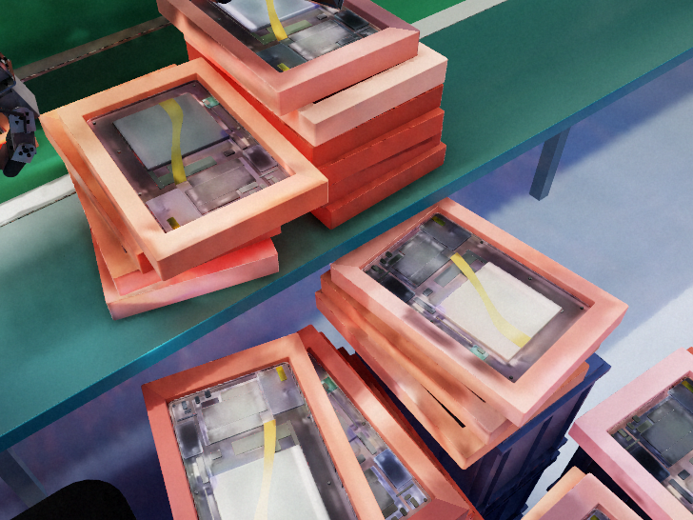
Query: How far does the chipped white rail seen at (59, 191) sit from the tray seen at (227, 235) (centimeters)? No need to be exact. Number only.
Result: 38
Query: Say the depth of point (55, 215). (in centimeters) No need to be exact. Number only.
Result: 91
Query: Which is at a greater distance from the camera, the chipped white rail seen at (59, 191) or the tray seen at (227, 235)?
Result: chipped white rail
